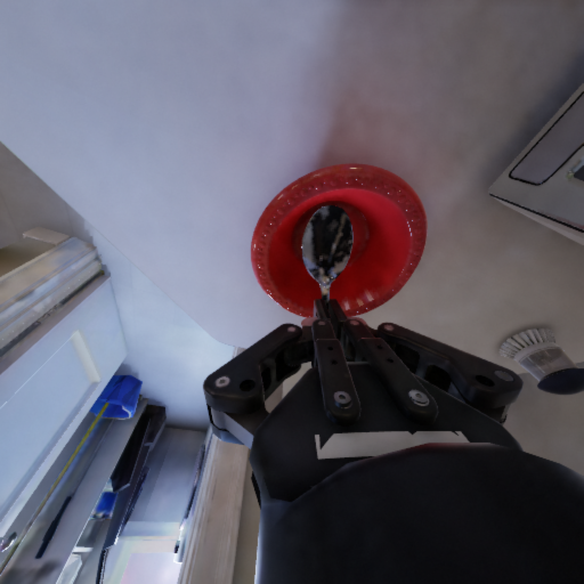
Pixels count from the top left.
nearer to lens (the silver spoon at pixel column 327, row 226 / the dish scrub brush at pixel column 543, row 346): The silver spoon.
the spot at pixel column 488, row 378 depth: 8.4 centimeters.
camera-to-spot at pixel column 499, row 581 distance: 2.3 centimeters.
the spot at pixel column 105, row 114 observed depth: 15.7 centimeters.
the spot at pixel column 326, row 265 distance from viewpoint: 16.4 centimeters.
